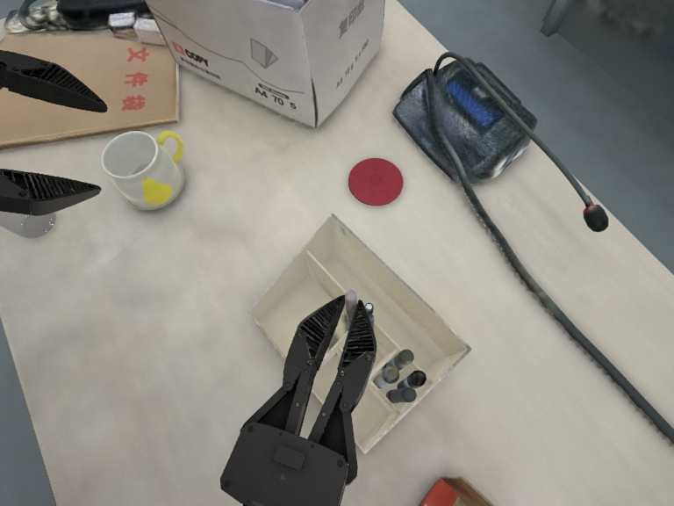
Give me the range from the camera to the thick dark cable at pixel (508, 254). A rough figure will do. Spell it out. fifty-seven centimetres
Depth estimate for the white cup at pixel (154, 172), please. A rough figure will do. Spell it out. fifty-five centimetres
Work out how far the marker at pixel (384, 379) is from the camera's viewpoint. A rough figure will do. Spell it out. thirty-seven centimetres
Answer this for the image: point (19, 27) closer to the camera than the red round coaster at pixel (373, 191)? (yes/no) no
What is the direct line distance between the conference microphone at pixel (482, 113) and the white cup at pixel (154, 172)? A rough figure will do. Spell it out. fifty-one centimetres
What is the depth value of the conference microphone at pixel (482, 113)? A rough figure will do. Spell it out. sixty-one centimetres
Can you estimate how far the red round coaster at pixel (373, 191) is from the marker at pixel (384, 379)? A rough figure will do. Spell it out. thirty-four centimetres
